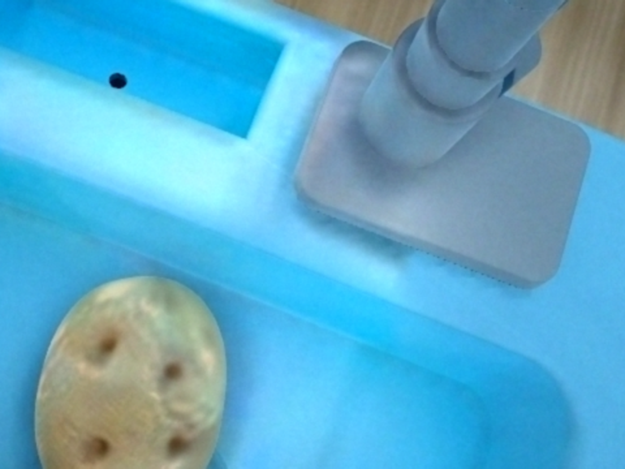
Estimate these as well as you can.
Tell me how far into the scene the gray faucet spout at pixel (x=436, y=97) sits, measured from the camera. Measure in centimetres. Number only.
Answer:
22.1
depth from camera for the spot at pixel (x=130, y=454)
Measure in centimetres. Number only.
Answer:
26.7
depth from camera for the spot at pixel (x=547, y=447)
Measure in centimetres. Number only.
Answer:
27.6
Distance of the spot at pixel (x=33, y=309) from camera < 67 cm? Reply YES or NO.
Answer:
YES
